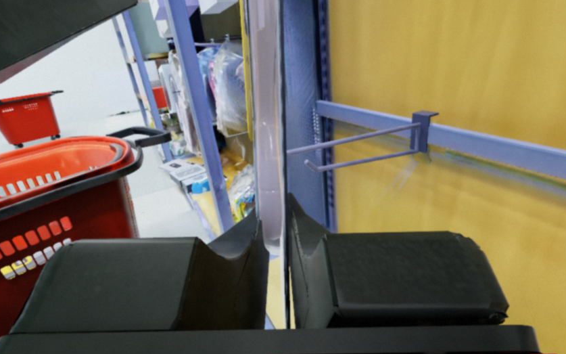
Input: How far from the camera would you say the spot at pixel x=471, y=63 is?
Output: About 36.8 cm.
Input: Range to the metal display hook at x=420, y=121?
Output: About 41.2 cm.
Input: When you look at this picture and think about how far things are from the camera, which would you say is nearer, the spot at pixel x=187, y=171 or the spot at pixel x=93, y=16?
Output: The spot at pixel x=93, y=16.
